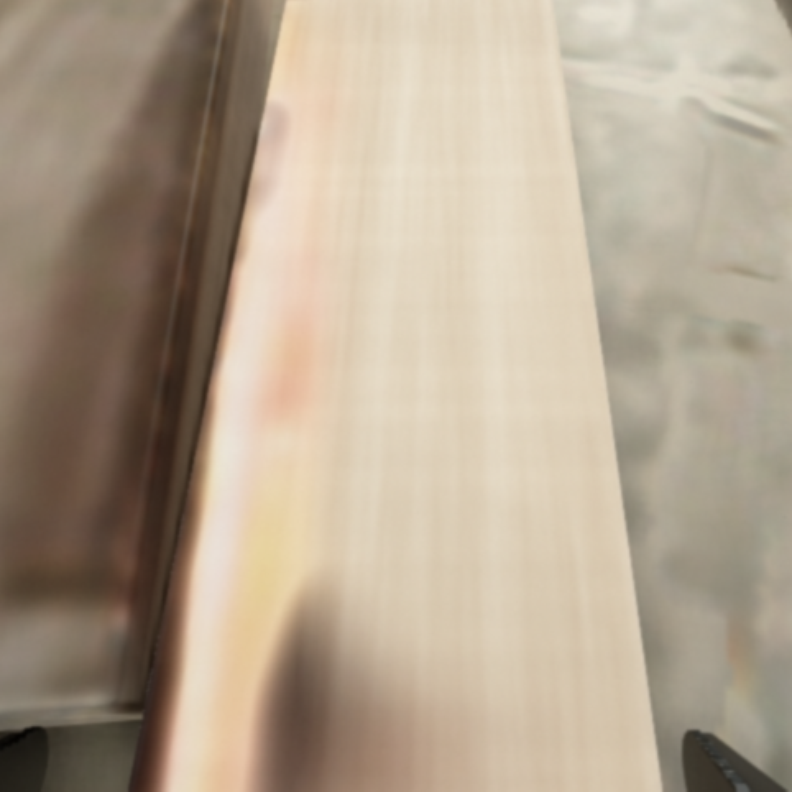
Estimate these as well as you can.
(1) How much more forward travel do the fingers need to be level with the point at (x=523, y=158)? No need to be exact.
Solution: 1 inch.
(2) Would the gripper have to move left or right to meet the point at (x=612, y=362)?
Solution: Right.
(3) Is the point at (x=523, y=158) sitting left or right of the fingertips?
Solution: Right.
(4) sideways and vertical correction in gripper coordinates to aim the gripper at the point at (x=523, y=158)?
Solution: It's 0.8 inches to the right and 2.7 inches up in the gripper's frame.
